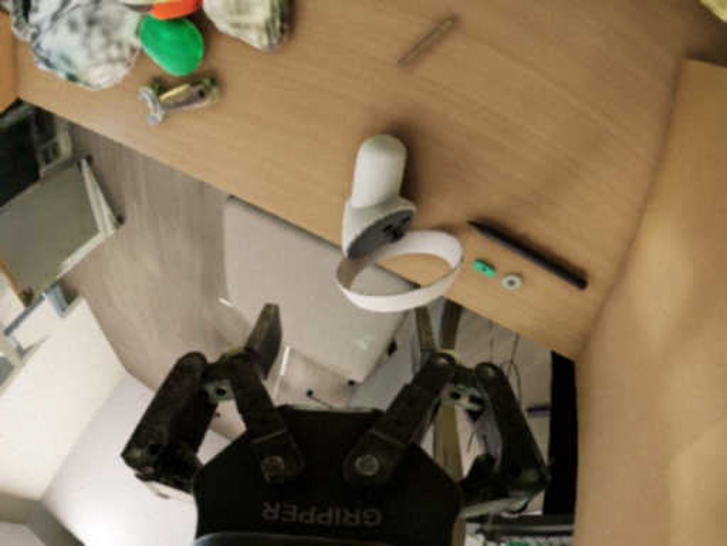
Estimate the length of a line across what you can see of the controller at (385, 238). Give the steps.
Actual size ≈ 10.8 cm
Edge pixels: (353, 185), (424, 304)
Size in the image = √((424 - 353)² + (304 - 185)²) = 139 px
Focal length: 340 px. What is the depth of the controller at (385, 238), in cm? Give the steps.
Depth = focal length · actual size / size in the image = 340 · 10.8 / 139 = 26.4 cm
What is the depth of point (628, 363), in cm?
21.4
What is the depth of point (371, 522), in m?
0.075
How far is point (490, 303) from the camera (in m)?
0.339
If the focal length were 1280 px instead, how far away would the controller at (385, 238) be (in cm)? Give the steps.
Depth = focal length · actual size / size in the image = 1280 · 10.8 / 139 = 99.5 cm
